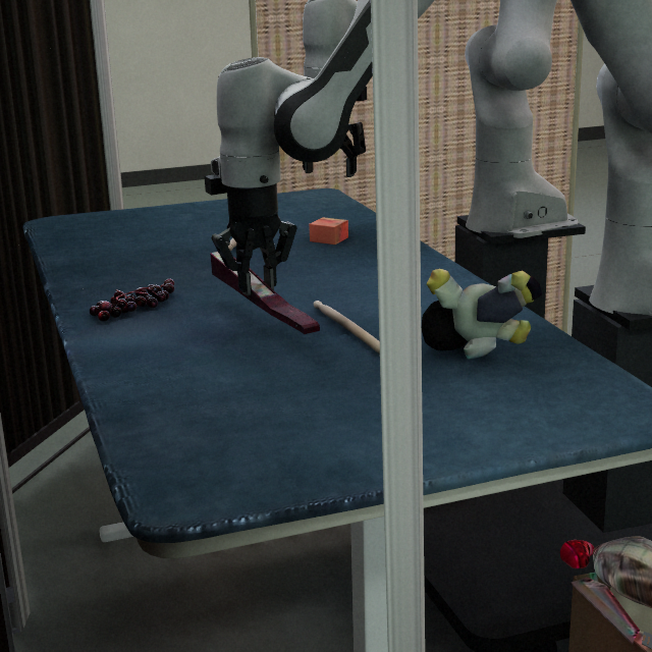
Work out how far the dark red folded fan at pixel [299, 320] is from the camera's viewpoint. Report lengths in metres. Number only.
1.55
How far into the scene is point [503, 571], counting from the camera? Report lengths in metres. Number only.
2.03
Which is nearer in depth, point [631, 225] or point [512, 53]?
point [631, 225]
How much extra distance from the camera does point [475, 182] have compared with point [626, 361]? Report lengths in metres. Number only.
0.46
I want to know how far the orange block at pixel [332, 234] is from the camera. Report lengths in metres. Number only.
2.10
